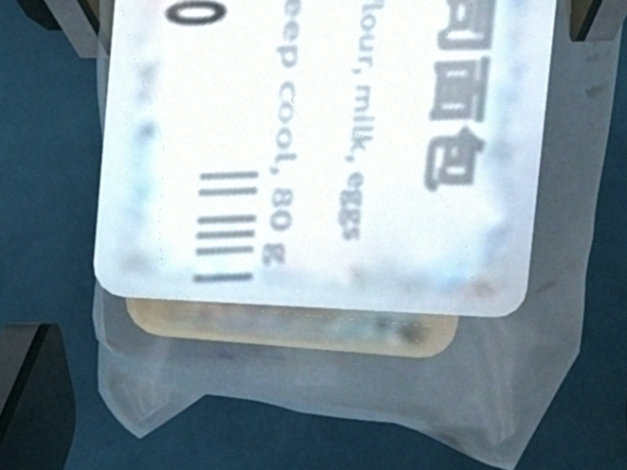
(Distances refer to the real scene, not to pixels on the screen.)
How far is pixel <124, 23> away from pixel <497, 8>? ~2.3 inches.
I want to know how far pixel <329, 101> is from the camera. ~5.8 inches.
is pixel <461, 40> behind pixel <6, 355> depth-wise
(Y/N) Y.
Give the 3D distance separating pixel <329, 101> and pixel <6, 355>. ~2.4 inches.
